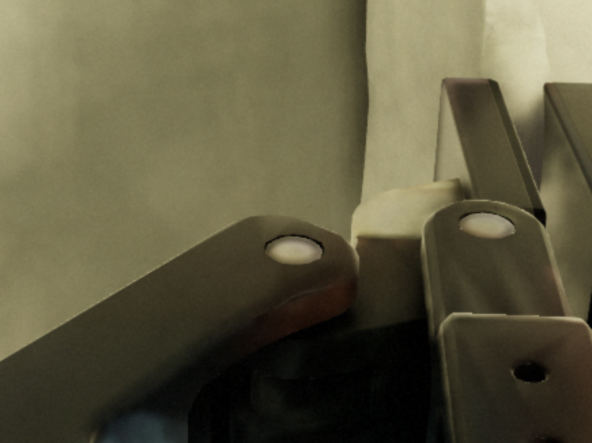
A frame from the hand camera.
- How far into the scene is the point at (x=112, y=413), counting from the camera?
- 0.098 meters.
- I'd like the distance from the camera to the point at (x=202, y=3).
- 0.236 meters.
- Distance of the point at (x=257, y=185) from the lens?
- 0.251 meters.
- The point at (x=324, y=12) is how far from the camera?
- 0.237 meters.
